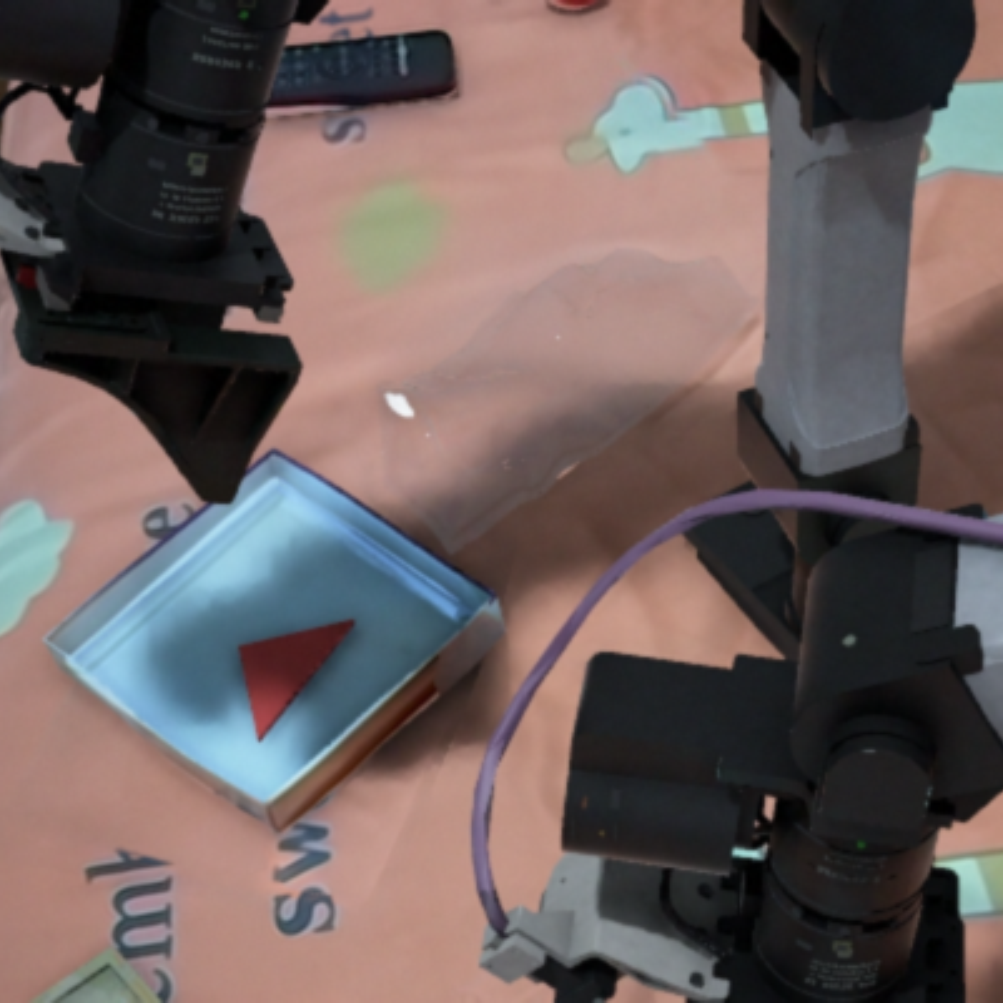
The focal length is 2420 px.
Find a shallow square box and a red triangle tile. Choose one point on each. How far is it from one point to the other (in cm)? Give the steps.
Shallow square box: pixel (409, 640), depth ≈ 123.9 cm
Red triangle tile: pixel (279, 680), depth ≈ 121.6 cm
Difference across the image ≈ 6.6 cm
Depth difference = 123.9 - 121.6 = 2.3 cm
Total distance = √(difference across the image² + depth difference²) = √(6.6² + 2.3²) = 7.0 cm
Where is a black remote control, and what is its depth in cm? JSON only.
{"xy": [394, 66], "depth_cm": 156.2}
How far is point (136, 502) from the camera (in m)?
1.31
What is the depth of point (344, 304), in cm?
142.9
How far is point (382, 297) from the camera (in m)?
1.43
